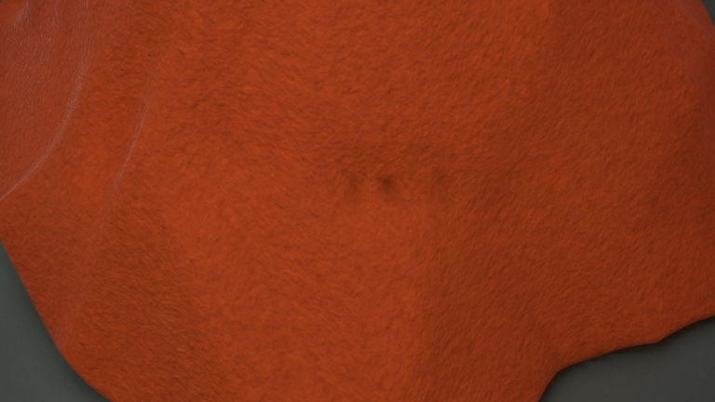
> is the surface at (499, 353) closer than 60cm to the camera
True or false?
true
> What's the depth to the surface at (534, 389)? Answer in centimeters. A rough figure will do. Answer in a sentence.
As far as I can tell, the surface at (534, 389) is 41cm from the camera.
> I'm checking: the surface at (340, 355) further than 20cm from the camera? True or false?
true
> Estimate the camera's range to the surface at (195, 25). Answer in centimeters. A rough figure will do. Answer in a sentence.
Measured from the camera, the surface at (195, 25) is 37cm away.
> Report the depth value at the surface at (307, 242). Answer in centimeters. A rough figure will do. Answer in a sentence.
The distance between the camera and the surface at (307, 242) comes out to 38cm.
